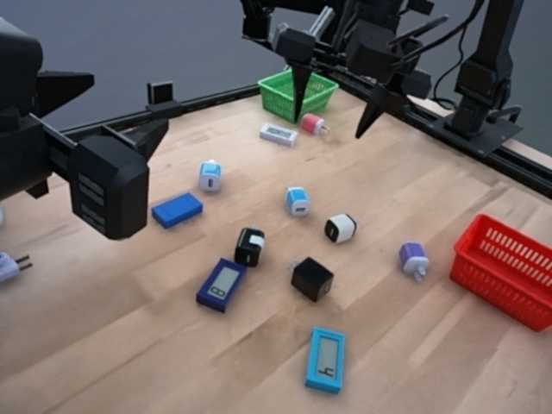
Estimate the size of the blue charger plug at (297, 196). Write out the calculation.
True size ≈ 4.1 cm
Edge pixels: (297, 187), (297, 215)
Apparent size = 215 - 187 = 28 px
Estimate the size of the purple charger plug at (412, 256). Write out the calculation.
True size ≈ 4.4 cm
Edge pixels: (406, 242), (420, 273)
Apparent size = sqrt((420 - 406)^2 + (273 - 242)^2) = 34 px
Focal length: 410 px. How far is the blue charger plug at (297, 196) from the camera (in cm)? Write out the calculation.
Distance from the camera = focal length * true size / apparent size = 410 * 4.1 / 28 = 60.0 cm
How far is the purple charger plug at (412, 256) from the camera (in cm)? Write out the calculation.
Distance from the camera = focal length * true size / apparent size = 410 * 4.4 / 34 = 53.1 cm
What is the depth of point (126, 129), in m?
0.694
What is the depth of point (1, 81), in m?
0.215
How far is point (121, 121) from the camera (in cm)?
67.8
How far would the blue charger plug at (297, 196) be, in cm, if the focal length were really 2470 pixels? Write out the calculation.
Distance from the camera = focal length * true size / apparent size = 2470 * 4.1 / 28 = 361.7 cm
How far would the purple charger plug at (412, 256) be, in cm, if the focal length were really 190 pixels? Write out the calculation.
Distance from the camera = focal length * true size / apparent size = 190 * 4.4 / 34 = 24.6 cm
